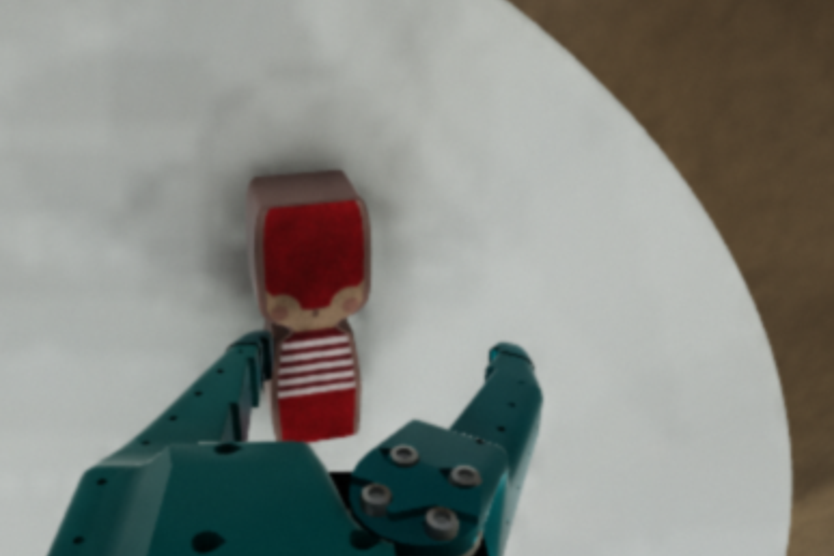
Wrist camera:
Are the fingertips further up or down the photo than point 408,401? up
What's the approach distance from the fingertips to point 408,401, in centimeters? 2.7 cm
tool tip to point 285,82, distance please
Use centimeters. 6.5 cm
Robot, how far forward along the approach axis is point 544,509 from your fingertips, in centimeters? 4.1 cm
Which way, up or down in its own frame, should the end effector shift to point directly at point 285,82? up
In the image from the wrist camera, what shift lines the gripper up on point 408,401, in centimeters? 2.6 cm right, 3.9 cm down
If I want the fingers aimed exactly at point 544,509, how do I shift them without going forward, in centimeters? 8.0 cm right, 9.6 cm down
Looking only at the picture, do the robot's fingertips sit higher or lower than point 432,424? higher
